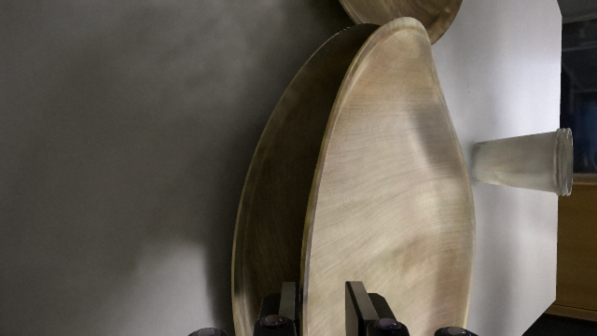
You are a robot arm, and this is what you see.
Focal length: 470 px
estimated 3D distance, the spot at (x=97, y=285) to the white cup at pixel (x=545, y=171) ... 46.1 centimetres
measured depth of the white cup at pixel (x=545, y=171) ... 48.5 centimetres
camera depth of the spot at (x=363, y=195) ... 26.6 centimetres
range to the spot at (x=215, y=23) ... 20.3 centimetres
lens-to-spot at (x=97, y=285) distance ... 15.9 centimetres
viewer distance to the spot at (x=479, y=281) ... 57.4 centimetres
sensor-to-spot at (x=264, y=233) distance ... 22.5 centimetres
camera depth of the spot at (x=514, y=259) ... 74.8 centimetres
